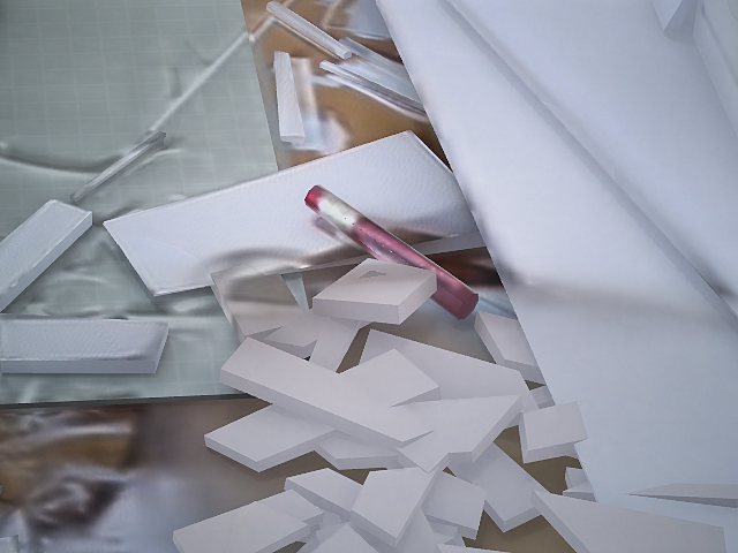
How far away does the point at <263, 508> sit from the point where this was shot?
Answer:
roughly 0.717 m
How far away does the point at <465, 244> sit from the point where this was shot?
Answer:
roughly 0.838 m
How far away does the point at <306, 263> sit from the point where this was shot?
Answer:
roughly 0.821 m
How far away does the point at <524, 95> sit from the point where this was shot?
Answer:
roughly 0.885 m
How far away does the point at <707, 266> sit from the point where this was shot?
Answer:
roughly 0.803 m
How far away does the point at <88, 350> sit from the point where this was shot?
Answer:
roughly 0.777 m
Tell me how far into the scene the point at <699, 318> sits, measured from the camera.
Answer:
roughly 0.793 m
